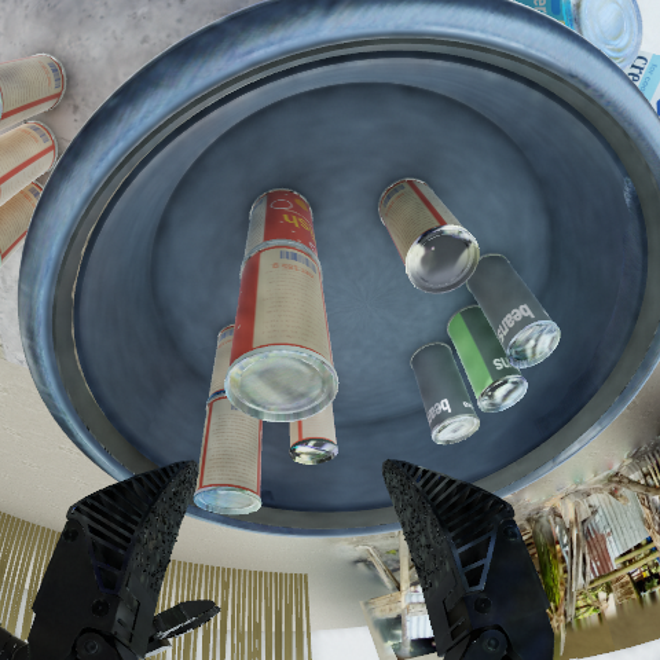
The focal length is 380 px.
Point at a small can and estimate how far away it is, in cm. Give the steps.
Pixel: (277, 278)
Edge pixels: (234, 332), (328, 332)
Apparent size = 328 - 234 = 94 px
Real size ~ 4.4 cm
Depth = focal length * real size / apparent size = 380 * 4.4 / 94 = 17.8 cm
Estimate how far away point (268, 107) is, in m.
0.236
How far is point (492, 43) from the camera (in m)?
0.095
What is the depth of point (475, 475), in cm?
39.3
